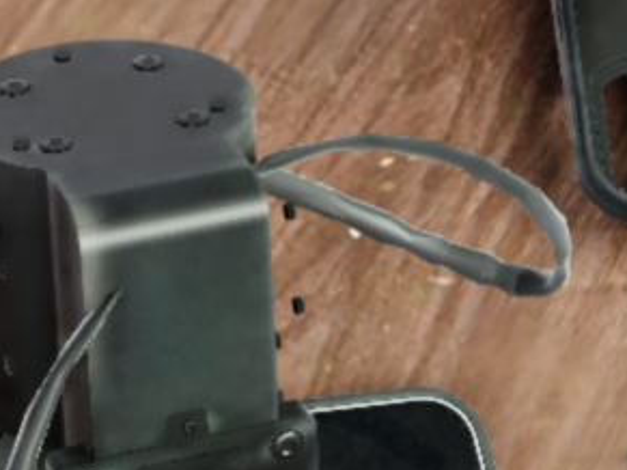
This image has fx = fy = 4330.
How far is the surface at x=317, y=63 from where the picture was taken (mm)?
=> 1083 millimetres
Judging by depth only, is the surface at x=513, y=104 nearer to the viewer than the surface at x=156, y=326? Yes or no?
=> no
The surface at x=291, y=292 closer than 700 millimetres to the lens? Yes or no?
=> no
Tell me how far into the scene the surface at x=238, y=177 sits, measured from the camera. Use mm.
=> 772 millimetres
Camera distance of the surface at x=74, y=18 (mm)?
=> 1076 millimetres
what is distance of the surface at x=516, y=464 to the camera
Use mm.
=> 1038 millimetres
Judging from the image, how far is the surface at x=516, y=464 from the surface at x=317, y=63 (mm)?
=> 117 millimetres
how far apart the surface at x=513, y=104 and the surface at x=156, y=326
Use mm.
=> 328 millimetres
